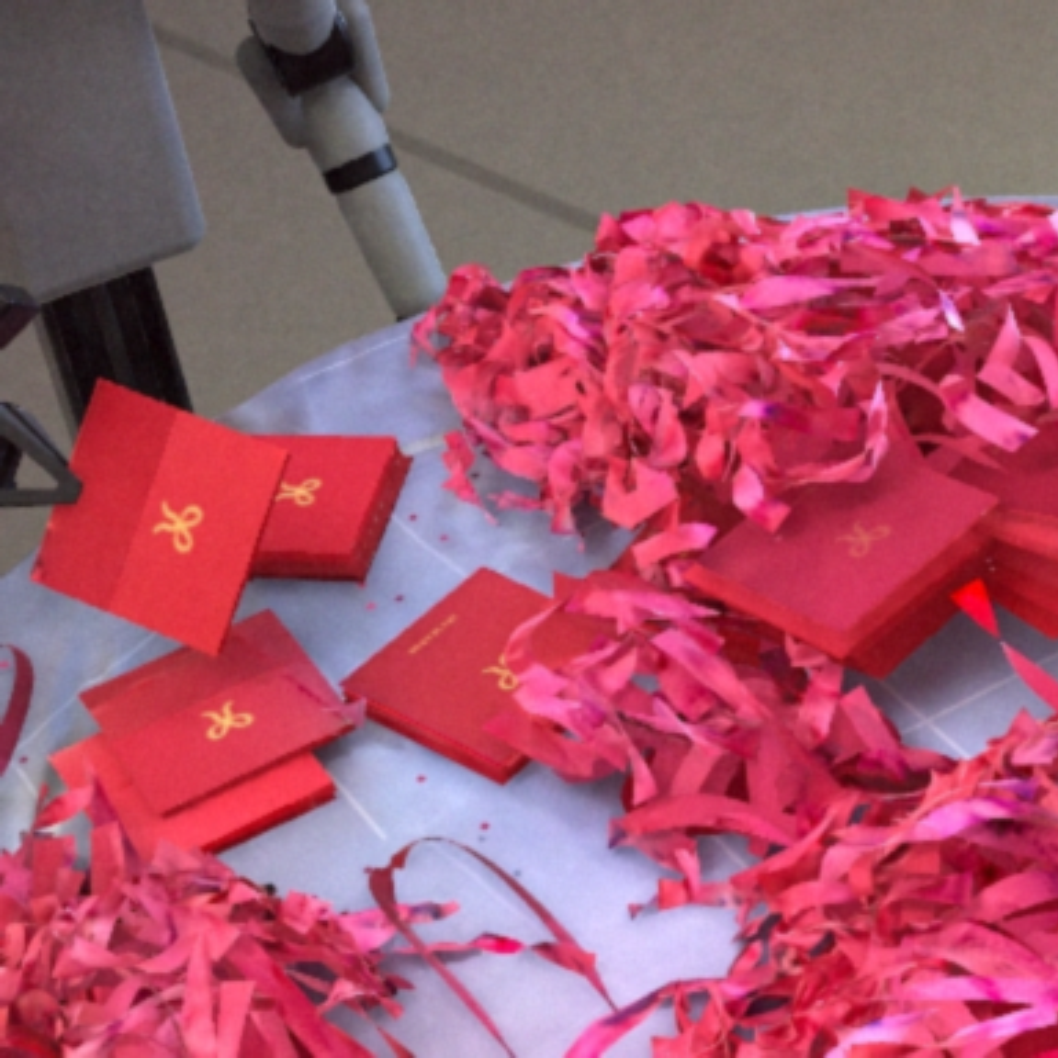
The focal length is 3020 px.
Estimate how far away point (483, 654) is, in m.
1.960
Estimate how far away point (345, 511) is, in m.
2.097
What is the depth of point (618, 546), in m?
2.062
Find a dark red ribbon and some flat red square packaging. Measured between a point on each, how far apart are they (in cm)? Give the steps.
Dark red ribbon: pixel (384, 874), depth ~ 183.5 cm
Flat red square packaging: pixel (152, 568), depth ~ 193.7 cm
Difference in the image plane ~ 24.4 cm
Depth difference = 193.7 - 183.5 = 10.2 cm
Straight-line distance = sqrt(difference in the image plane**2 + depth difference**2) = sqrt(24.4**2 + 10.2**2) = 26.4 cm
